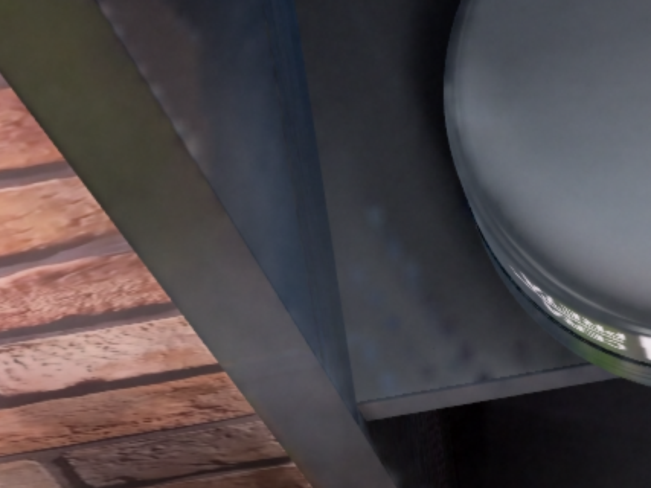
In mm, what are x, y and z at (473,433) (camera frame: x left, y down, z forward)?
(-38, 49, 916)

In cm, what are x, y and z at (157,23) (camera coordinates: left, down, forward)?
(2.1, -2.8, 45.2)

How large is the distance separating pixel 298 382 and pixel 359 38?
0.09 metres

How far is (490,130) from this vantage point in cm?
60.8

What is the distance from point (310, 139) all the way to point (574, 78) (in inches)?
2.36

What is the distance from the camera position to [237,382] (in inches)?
23.44

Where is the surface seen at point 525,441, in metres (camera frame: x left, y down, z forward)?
(-0.051, 0.051, 0.914)

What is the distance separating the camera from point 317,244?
62.4cm

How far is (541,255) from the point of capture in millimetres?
602

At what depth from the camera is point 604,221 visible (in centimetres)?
60.2

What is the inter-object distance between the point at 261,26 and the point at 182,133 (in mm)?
135

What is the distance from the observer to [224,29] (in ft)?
1.74

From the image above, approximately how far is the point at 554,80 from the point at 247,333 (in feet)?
0.27

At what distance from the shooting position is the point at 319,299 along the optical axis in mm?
609

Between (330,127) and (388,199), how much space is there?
0.058 ft

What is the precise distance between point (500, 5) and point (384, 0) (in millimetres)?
55

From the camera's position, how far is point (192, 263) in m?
0.52

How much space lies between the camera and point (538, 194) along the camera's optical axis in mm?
604
